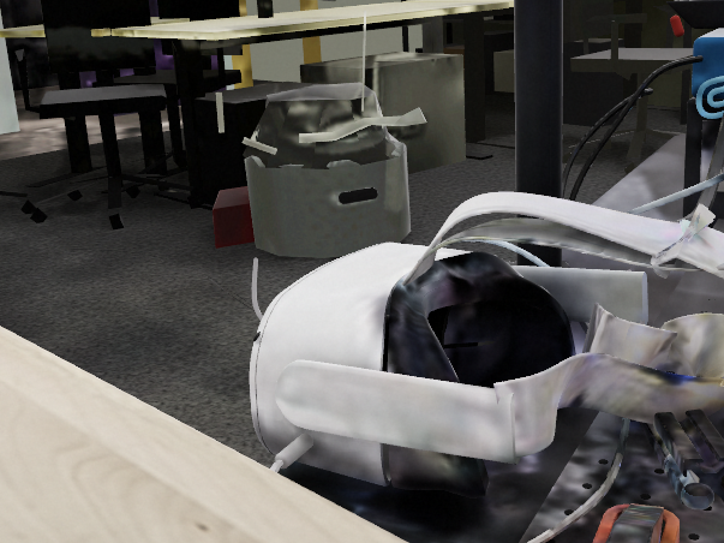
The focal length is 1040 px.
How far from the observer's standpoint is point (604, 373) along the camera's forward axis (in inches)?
18.26

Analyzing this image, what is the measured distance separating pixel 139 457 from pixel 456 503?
0.229 meters

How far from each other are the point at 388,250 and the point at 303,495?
0.317m

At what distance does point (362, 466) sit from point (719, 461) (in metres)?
0.155

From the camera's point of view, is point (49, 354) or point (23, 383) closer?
point (23, 383)

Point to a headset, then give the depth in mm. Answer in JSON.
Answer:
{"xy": [401, 407], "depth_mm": 428}

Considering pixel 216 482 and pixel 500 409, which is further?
pixel 500 409

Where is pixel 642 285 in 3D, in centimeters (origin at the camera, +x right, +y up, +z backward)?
(14.6, -0.7, -53.7)

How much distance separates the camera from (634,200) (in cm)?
101.1

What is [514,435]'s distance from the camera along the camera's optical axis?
405 mm

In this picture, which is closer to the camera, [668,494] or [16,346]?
[16,346]

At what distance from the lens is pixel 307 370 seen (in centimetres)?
45.3

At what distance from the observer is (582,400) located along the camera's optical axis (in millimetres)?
473

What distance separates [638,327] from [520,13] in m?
0.301

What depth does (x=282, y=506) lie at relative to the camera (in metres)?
0.245

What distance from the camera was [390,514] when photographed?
18.29 inches

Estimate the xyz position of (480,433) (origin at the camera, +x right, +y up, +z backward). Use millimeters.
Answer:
(47, -64, -410)

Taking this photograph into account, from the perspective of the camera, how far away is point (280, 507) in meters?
0.245
